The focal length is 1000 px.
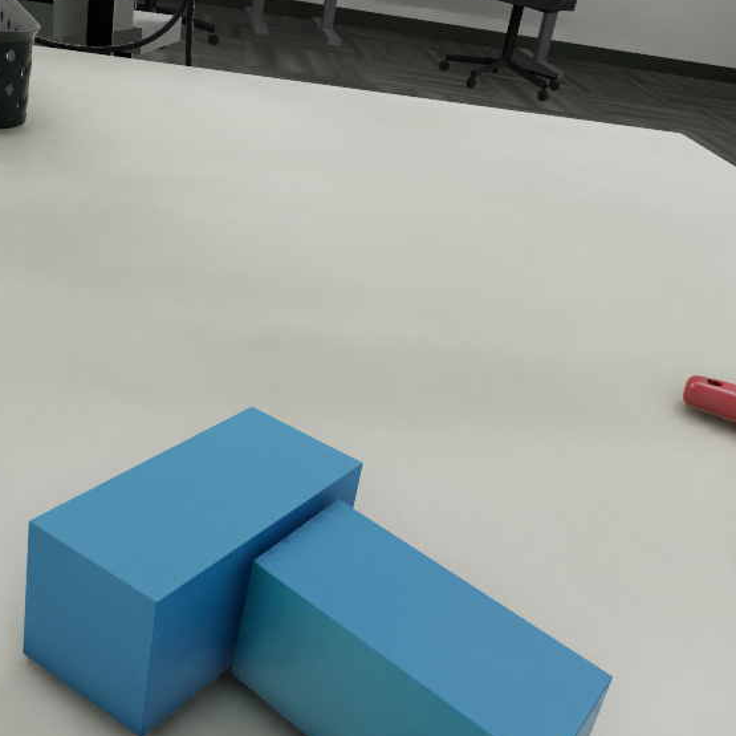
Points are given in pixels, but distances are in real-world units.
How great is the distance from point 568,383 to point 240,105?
1.431 feet

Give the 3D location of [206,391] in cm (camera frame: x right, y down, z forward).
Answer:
(-6.1, 0.9, 37.5)

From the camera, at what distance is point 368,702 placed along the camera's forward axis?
223 millimetres

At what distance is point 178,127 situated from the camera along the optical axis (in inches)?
26.93

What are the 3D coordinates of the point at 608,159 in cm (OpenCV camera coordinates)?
(19.9, -17.3, 82.7)

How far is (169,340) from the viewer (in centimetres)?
40.6

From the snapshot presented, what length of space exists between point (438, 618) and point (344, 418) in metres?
0.15

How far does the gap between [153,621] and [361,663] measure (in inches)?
1.83

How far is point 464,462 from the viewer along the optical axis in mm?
365

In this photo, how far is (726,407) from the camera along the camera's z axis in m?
0.43

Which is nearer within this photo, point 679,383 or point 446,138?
point 679,383

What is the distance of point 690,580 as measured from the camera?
1.071ft

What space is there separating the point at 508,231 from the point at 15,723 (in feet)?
1.48

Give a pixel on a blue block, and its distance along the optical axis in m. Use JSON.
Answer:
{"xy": [184, 532], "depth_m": 0.235}

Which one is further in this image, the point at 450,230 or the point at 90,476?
the point at 450,230

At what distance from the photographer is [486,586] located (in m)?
0.30

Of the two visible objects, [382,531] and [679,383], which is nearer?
[382,531]

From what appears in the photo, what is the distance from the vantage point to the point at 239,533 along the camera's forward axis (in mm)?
238
